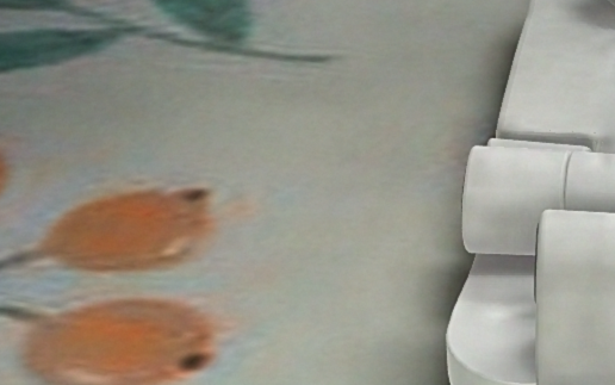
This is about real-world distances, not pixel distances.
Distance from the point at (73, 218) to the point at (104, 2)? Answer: 0.063 m
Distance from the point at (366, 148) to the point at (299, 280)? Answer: 0.035 m
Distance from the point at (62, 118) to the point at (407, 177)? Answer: 0.048 m
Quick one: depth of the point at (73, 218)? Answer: 0.523 m
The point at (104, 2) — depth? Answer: 0.579 m
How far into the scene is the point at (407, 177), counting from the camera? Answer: 0.530 m
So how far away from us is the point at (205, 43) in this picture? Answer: 0.567 m
